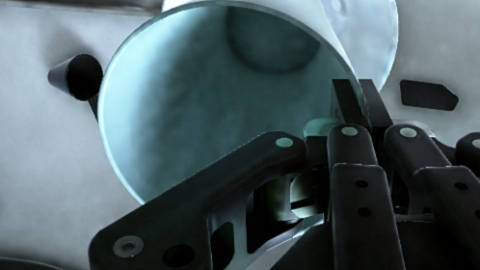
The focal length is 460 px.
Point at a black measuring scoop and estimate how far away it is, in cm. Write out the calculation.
Pixel: (71, 75)
Endpoints: (73, 97), (100, 64)
Size in the image = sqrt((100 - 73)**2 + (97 - 64)**2) = 43 px
Physical size ~ 2.9 cm
Distance = focal length * physical size / size in the image = 460 * 2.9 / 43 = 31.0 cm
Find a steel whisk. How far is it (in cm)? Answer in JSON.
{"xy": [112, 7], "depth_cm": 29.4}
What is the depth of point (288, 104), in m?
0.237
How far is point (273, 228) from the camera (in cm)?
12.3
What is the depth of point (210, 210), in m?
0.097
